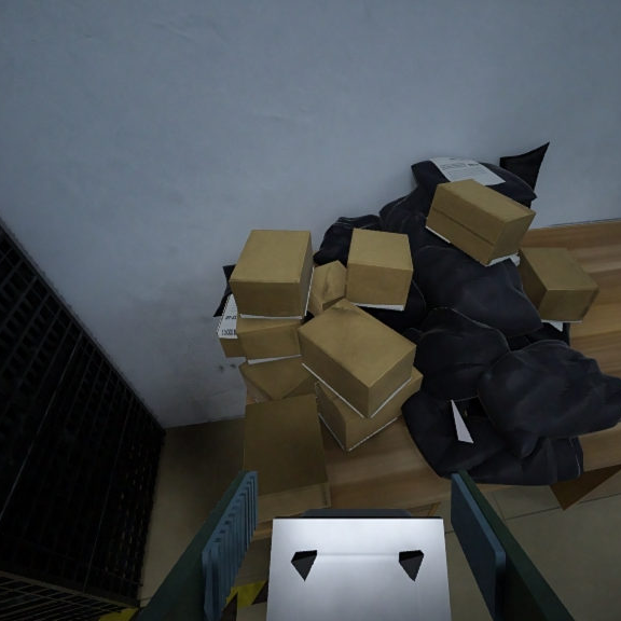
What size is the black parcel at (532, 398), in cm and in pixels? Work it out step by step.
Physical size ≈ 16.5 cm
Edge pixels: (487, 414), (605, 374)
Apparent size = sqrt((605 - 487)^2 + (414 - 374)^2) = 125 px
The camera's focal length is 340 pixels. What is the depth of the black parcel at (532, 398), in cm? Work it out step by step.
Depth = focal length * physical size / apparent size = 340 * 16.5 / 125 = 44.9 cm
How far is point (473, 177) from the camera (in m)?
0.662
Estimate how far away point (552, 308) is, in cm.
58.7
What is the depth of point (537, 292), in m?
0.590
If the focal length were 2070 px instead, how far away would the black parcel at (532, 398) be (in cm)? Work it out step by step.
Depth = focal length * physical size / apparent size = 2070 * 16.5 / 125 = 273.2 cm
